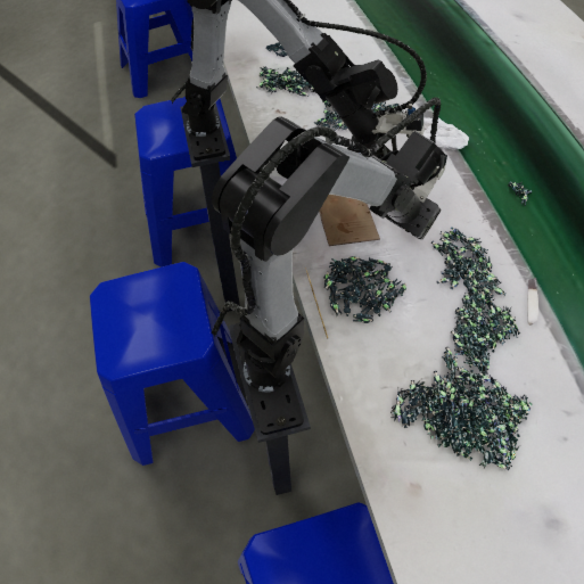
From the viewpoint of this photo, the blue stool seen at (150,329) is 1.28m away.
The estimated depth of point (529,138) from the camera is 1.24m.
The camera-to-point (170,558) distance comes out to 1.40m.
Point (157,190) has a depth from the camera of 1.68m.
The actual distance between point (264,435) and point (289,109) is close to 0.77m.
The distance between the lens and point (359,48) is 1.43m.
